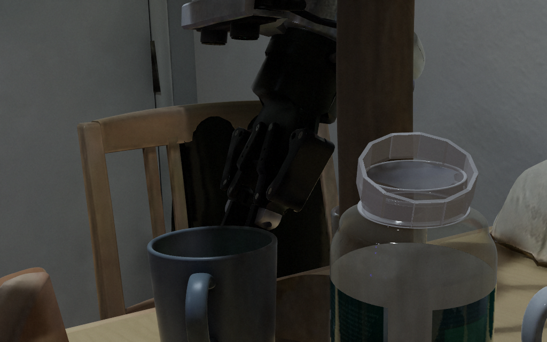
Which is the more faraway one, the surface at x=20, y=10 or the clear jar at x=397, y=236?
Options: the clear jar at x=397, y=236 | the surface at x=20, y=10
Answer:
the surface at x=20, y=10
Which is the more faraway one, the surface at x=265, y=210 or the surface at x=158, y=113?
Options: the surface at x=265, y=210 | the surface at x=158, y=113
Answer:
the surface at x=158, y=113
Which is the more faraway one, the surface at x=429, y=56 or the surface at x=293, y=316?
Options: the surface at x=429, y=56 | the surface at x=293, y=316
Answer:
the surface at x=429, y=56
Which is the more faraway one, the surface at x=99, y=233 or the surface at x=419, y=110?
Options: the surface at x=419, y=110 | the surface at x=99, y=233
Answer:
the surface at x=419, y=110
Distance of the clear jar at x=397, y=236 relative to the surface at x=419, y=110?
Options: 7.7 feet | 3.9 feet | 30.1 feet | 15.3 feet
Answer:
3.9 feet
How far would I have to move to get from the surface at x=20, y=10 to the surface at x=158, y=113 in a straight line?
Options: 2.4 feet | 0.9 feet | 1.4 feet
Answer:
2.4 feet
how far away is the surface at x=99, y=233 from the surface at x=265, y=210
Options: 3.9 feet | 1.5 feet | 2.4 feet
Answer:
2.4 feet
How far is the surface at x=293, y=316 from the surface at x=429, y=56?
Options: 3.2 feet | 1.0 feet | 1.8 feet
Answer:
3.2 feet
